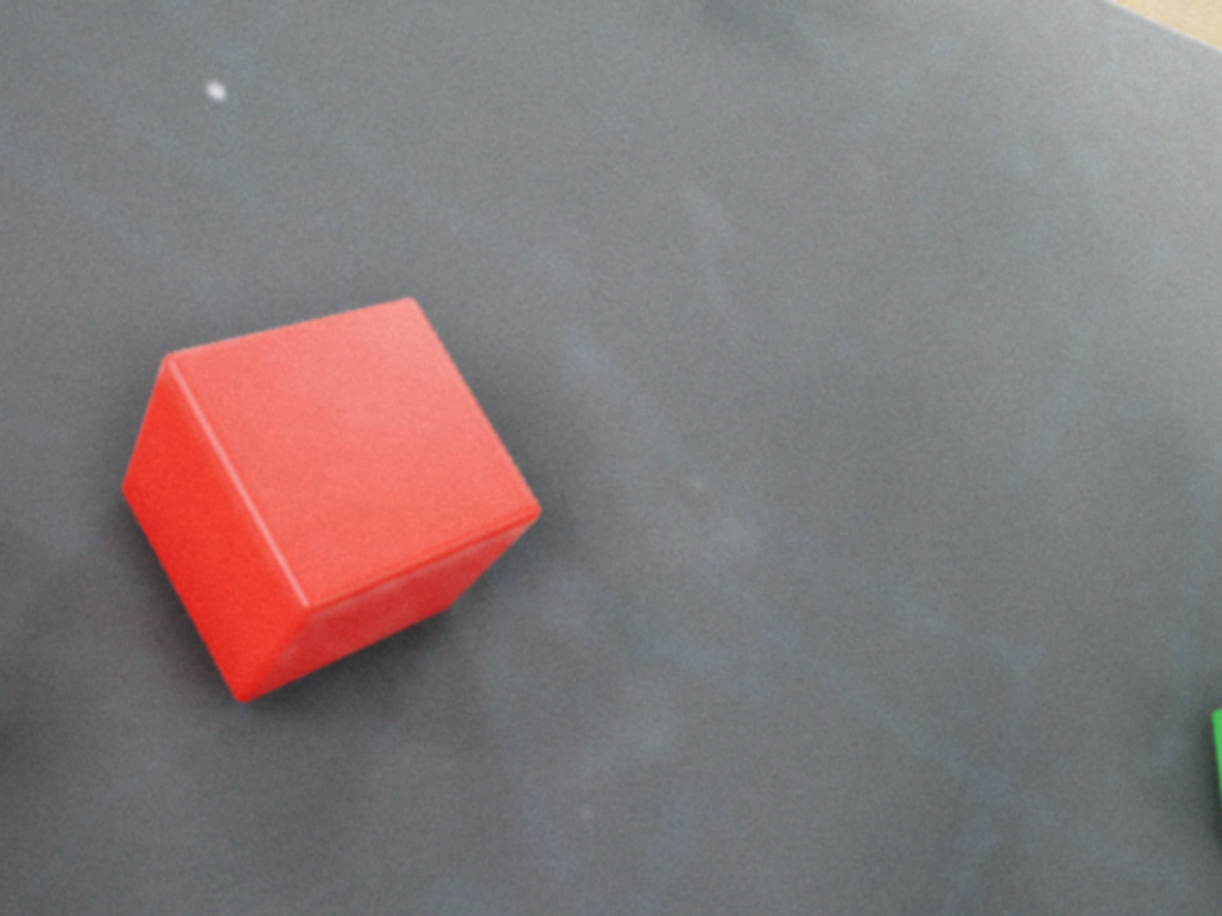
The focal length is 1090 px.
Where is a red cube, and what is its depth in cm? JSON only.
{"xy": [304, 531], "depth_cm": 10.6}
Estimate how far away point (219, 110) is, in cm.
16.1
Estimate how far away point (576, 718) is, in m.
0.15
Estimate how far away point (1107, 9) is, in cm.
37.9
